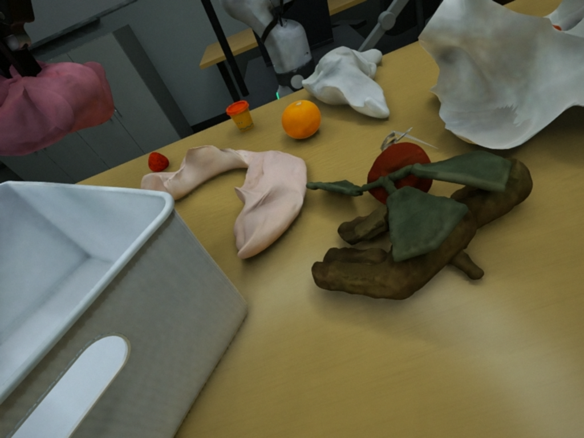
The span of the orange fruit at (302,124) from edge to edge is 7.2 centimeters.
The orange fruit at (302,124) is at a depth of 50.2 centimeters.
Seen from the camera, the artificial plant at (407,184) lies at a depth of 30.2 centimeters.
